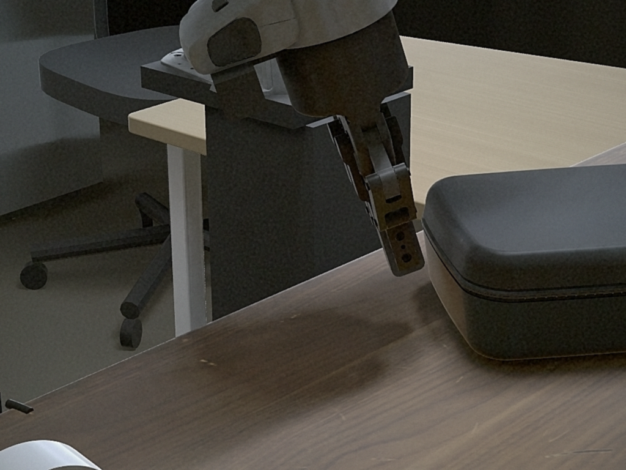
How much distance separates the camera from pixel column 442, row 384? 36.6 in
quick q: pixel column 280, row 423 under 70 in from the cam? yes
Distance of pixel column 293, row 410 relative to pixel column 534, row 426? 5.4 in
